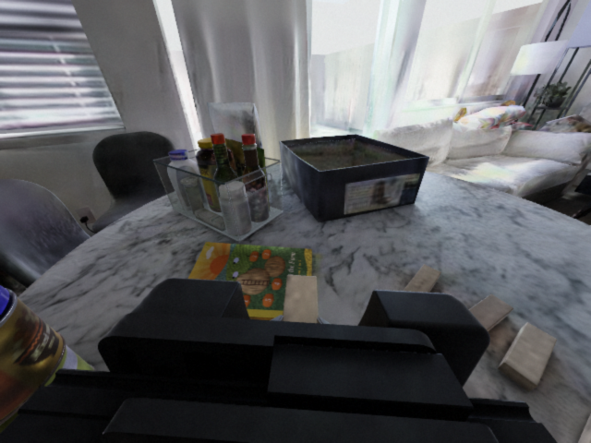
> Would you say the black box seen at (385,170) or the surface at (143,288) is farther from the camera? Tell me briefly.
I'd go with the black box seen at (385,170).
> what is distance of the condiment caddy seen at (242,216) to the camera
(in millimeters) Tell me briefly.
Somewhere near 396 millimeters.
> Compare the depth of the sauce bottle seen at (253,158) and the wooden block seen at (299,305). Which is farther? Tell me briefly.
The sauce bottle lies farther out.
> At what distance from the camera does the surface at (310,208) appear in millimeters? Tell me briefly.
Maybe 492 millimeters.
